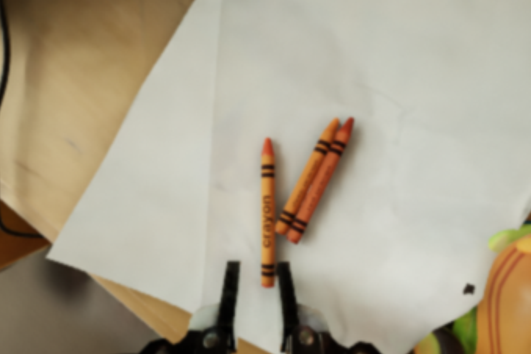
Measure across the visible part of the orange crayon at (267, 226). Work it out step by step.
Actual size: about 8.8 cm
Edge pixels: (267, 137), (267, 287)
Apparent size = 287 - 137 = 150 px
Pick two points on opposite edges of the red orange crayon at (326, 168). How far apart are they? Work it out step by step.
Actual size: about 8.0 cm
Edge pixels: (291, 242), (352, 117)
Apparent size = sqrt((352 - 291)^2 + (242 - 117)^2) = 139 px
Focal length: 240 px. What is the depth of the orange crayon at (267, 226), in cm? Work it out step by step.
Distance = focal length * actual size / apparent size = 240 * 8.8 / 150 = 14.1 cm
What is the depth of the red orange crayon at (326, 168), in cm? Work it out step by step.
Distance = focal length * actual size / apparent size = 240 * 8.0 / 139 = 13.8 cm
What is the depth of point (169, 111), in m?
0.138
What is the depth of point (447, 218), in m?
0.137
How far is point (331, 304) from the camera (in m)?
0.150
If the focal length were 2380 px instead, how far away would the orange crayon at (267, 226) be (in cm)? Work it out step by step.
Distance = focal length * actual size / apparent size = 2380 * 8.8 / 150 = 139.6 cm
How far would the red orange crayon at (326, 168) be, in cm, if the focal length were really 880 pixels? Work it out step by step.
Distance = focal length * actual size / apparent size = 880 * 8.0 / 139 = 50.6 cm
